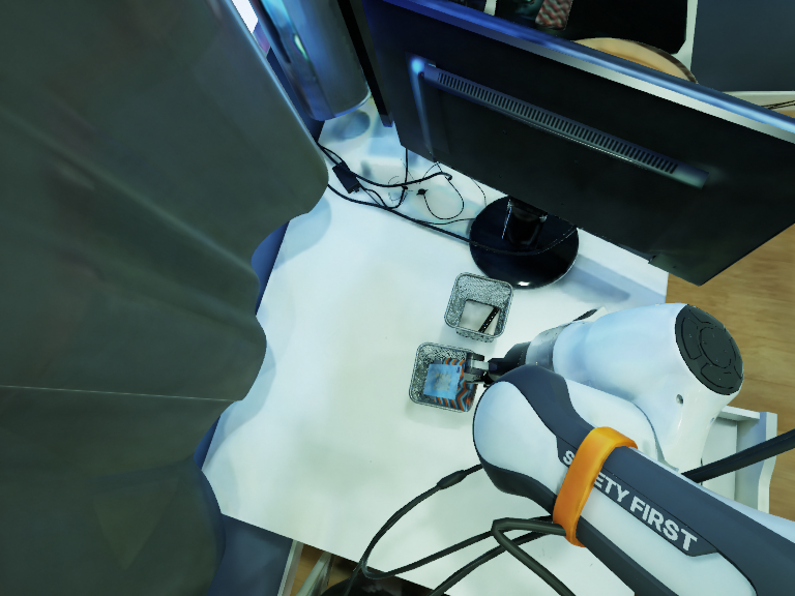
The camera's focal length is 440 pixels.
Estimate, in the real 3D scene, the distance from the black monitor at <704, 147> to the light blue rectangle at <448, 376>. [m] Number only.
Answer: 0.455
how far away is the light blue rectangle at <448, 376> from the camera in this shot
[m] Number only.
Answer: 0.724
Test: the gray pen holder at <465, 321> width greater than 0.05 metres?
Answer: Yes.
